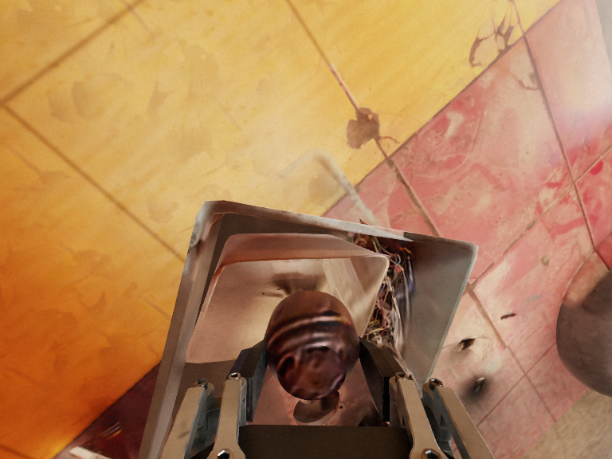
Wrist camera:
the surface at (194, 408) to the surface at (225, 322) dist = 17 centimetres.
camera depth of the surface at (417, 271) = 31 centimetres.
closer one (the surface at (295, 446), the surface at (225, 322)) = The surface at (295, 446).
spatial distance the surface at (236, 411) to the surface at (331, 291) = 21 centimetres.
the surface at (417, 271) / the surface at (273, 449) distance = 28 centimetres.
the surface at (236, 411) distance from lens = 8 centimetres.
sensor-to-surface at (194, 408) distance = 8 centimetres.
the surface at (331, 291) camera distance = 28 centimetres.
